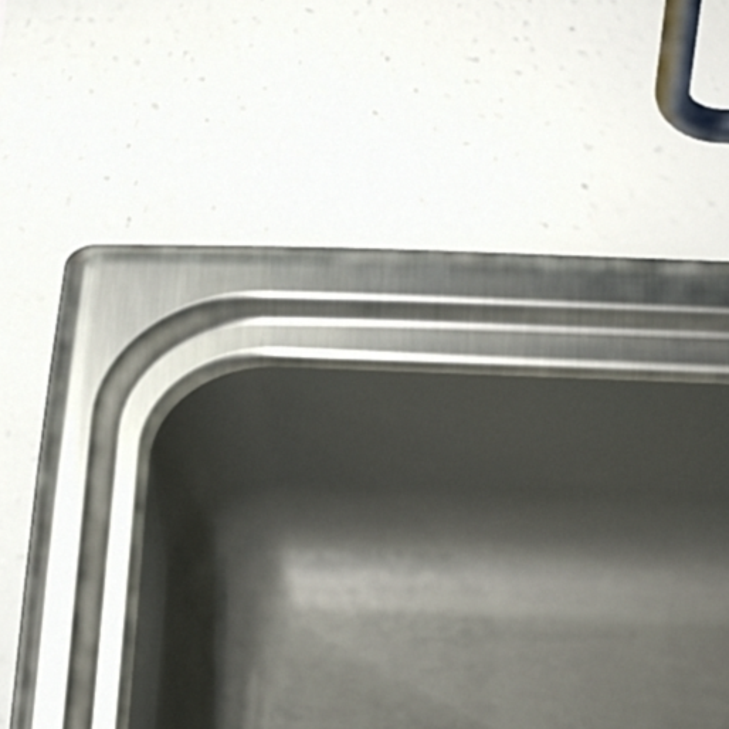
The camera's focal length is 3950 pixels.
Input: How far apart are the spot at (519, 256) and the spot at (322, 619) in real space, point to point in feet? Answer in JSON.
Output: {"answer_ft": 0.6}
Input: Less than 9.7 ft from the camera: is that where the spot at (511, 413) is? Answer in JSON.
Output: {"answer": true}
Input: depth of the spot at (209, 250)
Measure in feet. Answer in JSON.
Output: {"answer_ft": 5.3}
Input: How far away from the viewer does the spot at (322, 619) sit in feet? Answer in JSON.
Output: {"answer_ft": 5.5}
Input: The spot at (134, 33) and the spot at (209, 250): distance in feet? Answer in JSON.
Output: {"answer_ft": 0.4}
